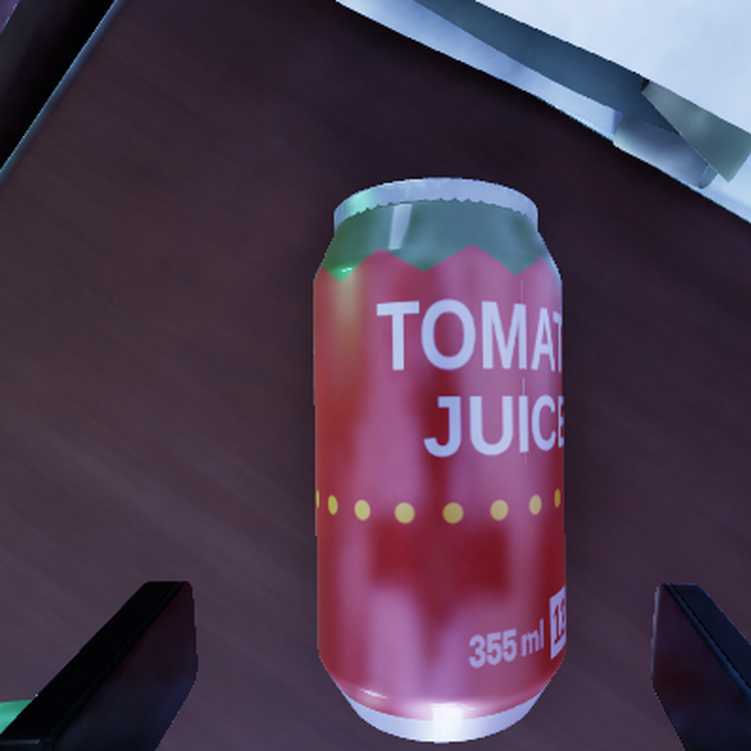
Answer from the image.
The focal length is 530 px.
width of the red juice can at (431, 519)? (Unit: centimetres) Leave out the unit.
5.9
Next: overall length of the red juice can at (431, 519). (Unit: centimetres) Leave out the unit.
12.3
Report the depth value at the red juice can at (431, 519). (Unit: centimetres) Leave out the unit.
11.2
